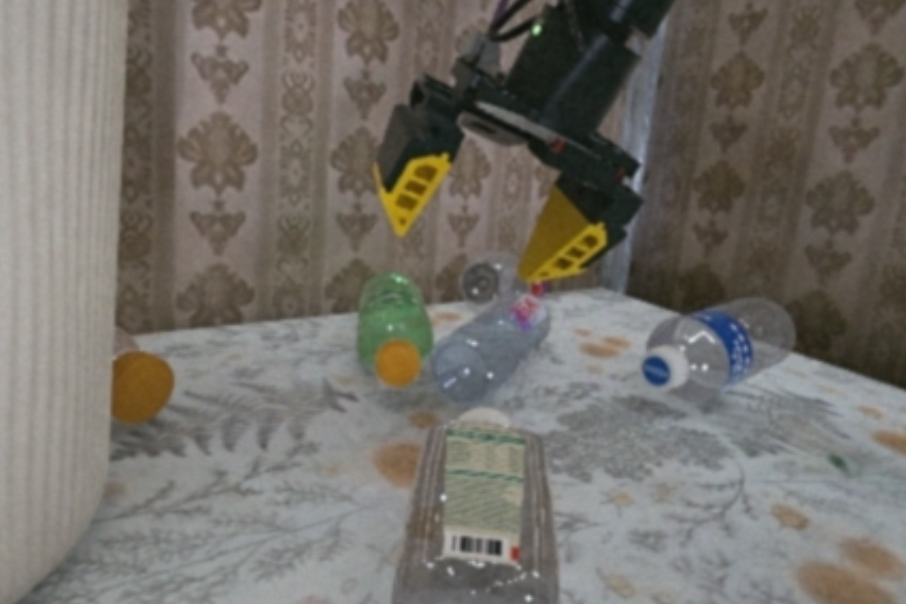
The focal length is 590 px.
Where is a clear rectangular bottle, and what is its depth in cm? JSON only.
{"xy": [492, 490], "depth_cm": 22.0}
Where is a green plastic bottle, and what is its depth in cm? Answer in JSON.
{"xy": [394, 311], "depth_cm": 43.5}
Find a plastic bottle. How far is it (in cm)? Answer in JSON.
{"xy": [517, 324], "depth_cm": 45.9}
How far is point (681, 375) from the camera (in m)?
0.423
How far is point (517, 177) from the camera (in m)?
0.740
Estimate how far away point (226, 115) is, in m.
0.523
